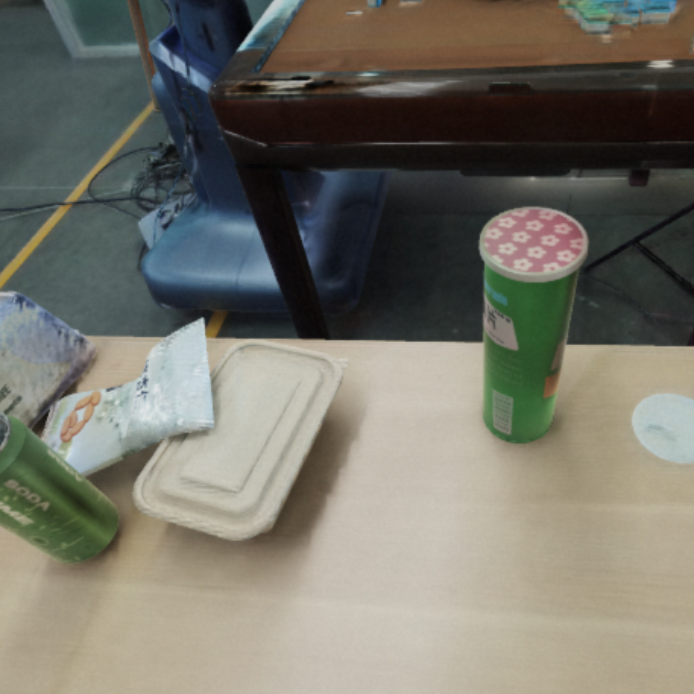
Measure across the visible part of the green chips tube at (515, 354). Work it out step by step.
Physical size: about 6.1 cm
Edge pixels: (483, 352), (563, 357)
Size in the image = sqrt((563 - 483)^2 + (357 - 352)^2) = 80 px
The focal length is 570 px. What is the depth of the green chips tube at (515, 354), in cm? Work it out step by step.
Depth = focal length * physical size / size in the image = 570 * 6.1 / 80 = 43.5 cm
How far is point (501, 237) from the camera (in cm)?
37.8
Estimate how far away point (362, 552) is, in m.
0.455
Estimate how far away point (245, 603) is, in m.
0.436
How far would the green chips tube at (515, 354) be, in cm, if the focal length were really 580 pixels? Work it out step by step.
Depth = focal length * physical size / size in the image = 580 * 6.1 / 80 = 44.2 cm
